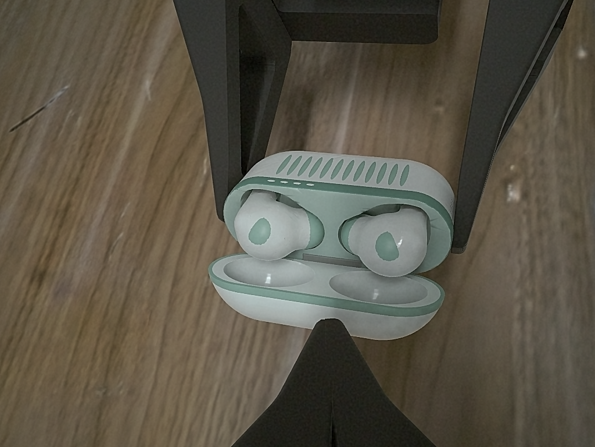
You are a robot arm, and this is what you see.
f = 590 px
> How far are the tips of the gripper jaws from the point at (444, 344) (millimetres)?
115
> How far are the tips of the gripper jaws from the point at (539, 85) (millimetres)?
193
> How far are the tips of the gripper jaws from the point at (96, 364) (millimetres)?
158
